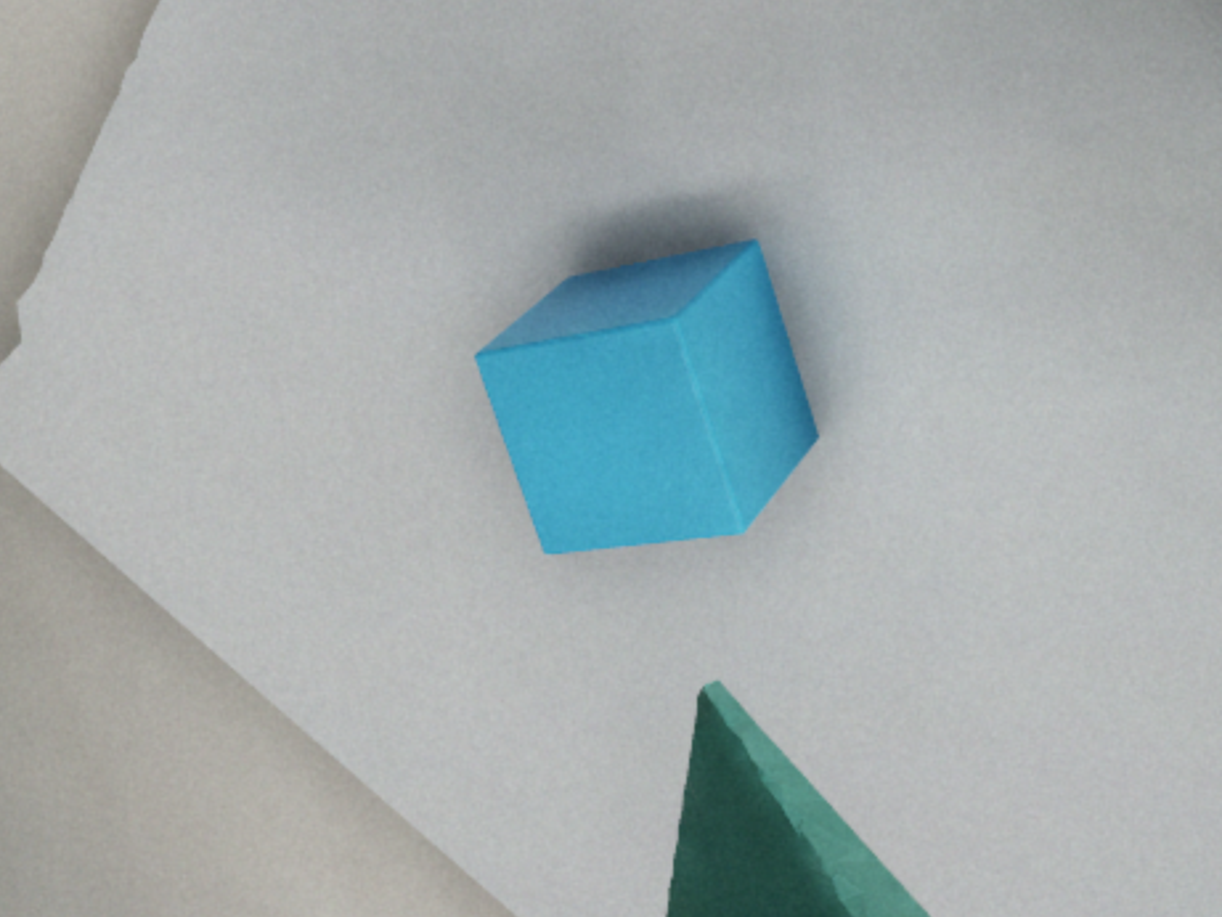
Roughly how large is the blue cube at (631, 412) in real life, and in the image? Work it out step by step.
True span ≈ 2.7 cm
Opposite edges: (508, 450), (795, 362)
Apparent span = √((795 - 508)² + (450 - 362)²) = 300 px
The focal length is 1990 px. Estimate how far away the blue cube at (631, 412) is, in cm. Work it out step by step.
Depth = focal length · true span / apparent span = 1990 · 2.7 / 300 = 17.9 cm
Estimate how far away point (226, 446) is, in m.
0.221
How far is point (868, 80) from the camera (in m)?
0.166
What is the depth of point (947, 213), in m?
0.167
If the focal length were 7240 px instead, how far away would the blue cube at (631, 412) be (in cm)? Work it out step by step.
Depth = focal length · true span / apparent span = 7240 · 2.7 / 300 = 65.2 cm
